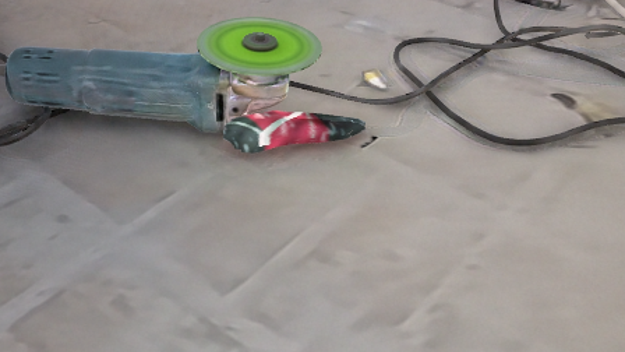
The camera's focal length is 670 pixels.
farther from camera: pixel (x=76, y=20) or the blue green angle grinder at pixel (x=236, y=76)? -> pixel (x=76, y=20)
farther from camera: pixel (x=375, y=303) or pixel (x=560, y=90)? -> pixel (x=560, y=90)
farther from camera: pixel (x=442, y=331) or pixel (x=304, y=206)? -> pixel (x=304, y=206)
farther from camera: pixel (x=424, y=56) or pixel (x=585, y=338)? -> pixel (x=424, y=56)
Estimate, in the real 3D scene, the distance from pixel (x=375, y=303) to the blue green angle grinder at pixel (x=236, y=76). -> 246 mm
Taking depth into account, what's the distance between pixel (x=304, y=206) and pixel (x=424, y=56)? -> 301 mm
